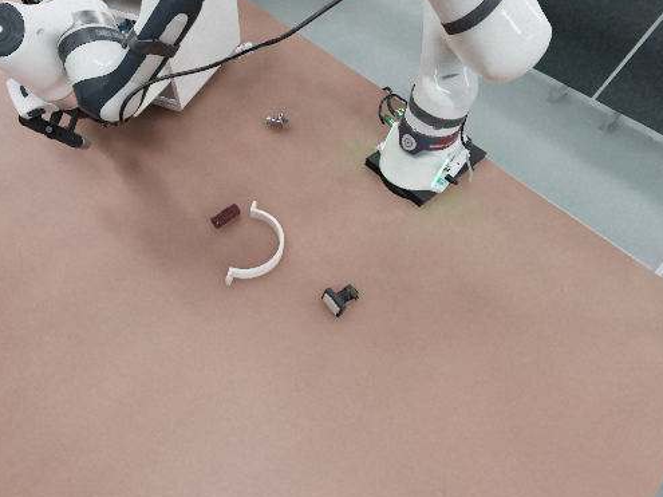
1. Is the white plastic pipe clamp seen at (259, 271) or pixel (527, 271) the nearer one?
the white plastic pipe clamp seen at (259, 271)
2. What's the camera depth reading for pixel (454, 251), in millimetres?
854 mm
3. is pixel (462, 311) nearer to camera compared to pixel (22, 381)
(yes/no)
no
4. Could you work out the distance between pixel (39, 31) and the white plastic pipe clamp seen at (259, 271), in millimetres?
500 mm
